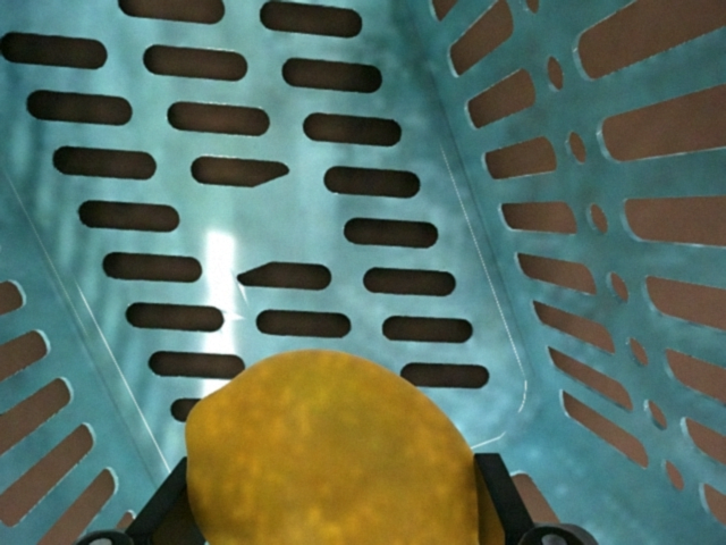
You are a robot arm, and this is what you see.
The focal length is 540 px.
Query: How much left-right adjustment before the fingers are lined up with the light blue basket at column 133, row 392 (centimeters)? Return JSON. Count right as positive.
Result: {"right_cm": -9.2}
Query: how much further forward from the fingertips to the light blue basket at column 133, row 392
[centimeters] Return JSON.
Result: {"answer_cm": 6.6}
